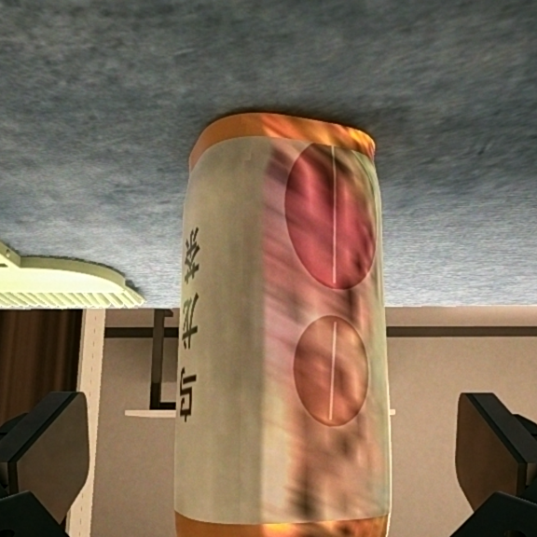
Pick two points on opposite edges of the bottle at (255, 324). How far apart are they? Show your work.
True span ≈ 6.6 cm
Endpoints: (179, 324), (385, 324)
Span in pixels = 385 - 179 = 206 px
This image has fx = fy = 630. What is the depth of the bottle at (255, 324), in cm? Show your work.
Depth = focal length × true span / span in pixels = 630 × 6.6 / 206 = 20.2 cm
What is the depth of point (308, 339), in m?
0.182
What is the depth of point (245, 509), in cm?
16.7
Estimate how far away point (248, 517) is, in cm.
16.6
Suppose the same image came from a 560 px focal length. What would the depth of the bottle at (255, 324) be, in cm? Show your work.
Depth = focal length × true span / span in pixels = 560 × 6.6 / 206 = 17.9 cm
